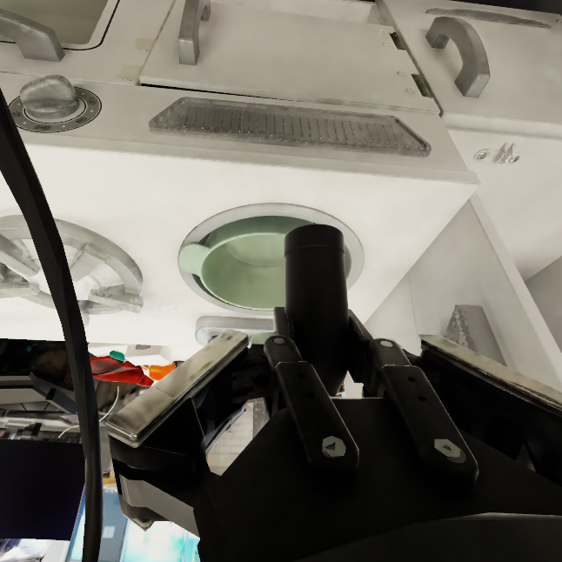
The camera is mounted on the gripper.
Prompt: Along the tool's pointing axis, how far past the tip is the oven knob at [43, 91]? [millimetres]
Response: 79

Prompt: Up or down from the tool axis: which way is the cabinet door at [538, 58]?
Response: up

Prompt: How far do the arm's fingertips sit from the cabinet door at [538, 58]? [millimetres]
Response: 411

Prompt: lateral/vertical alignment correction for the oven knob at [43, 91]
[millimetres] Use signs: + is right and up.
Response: -168, 127

